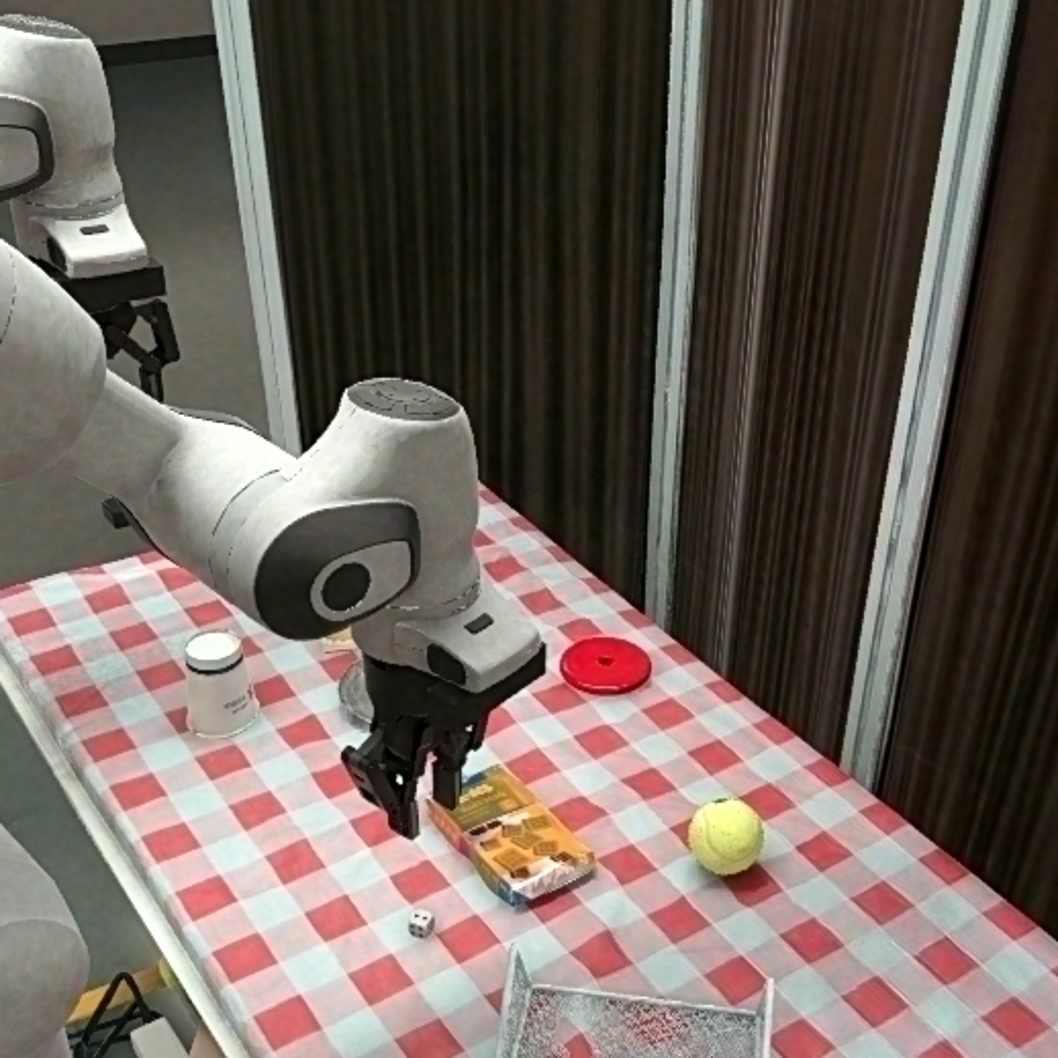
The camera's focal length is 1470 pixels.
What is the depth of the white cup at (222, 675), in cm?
143.0
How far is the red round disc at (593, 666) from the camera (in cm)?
153.5
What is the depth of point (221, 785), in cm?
137.1
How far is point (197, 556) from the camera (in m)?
0.876
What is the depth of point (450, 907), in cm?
126.3
